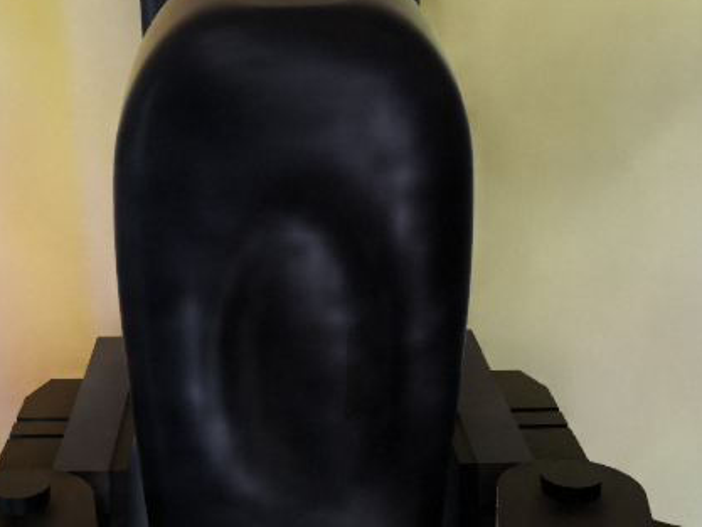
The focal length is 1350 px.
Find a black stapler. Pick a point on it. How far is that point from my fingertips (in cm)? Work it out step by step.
Where the fingertips would meet: pixel (286, 436), depth ~ 15.0 cm
Black stapler: pixel (340, 401), depth ~ 11.0 cm
Ahead = object depth - fingertip depth = 11.0 - 15.0 = -4.0 cm
Right of the fingertips ~ 0.3 cm
Down from the fingertips ~ -1.2 cm
Distance = sqrt(ahead**2 + right**2 + down**2) = sqrt((-4.0)**2 + 0.3**2 + (-1.2)**2) = 4.2 cm
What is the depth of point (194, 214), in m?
0.101
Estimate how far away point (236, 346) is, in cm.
10.7
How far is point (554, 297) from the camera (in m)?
0.174
